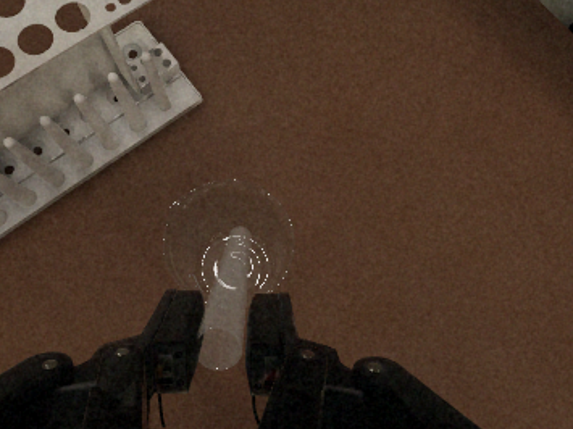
**Question:** Give me the range from the camera to the white test tube rack @ (162,94). No need to be exact.
**Answer:** Around 33 centimeters

**Question:** What's the spatial distance between the white test tube rack @ (162,94) and the translucent test tube @ (218,326)? No need to be exact.
**Answer:** Around 25 centimeters

**Question:** What distance separates the translucent test tube @ (218,326) from the camera? No need to be exact.
**Answer:** Around 14 centimeters

**Question:** At what distance from the camera does the surface at (546,28) appear? No need to be exact.
**Answer:** Around 41 centimeters

**Question:** Along the viewing direction, how far away is the surface at (87,342)? No need to be exact.
**Answer:** Around 30 centimeters

**Question:** quick q: the surface at (360,287) under 10 centimeters from the cam?
**Answer:** No

**Question:** Find the real distance, not the image one, between the surface at (87,342) and the surface at (546,28). No need to be exact.
**Answer:** Around 49 centimeters

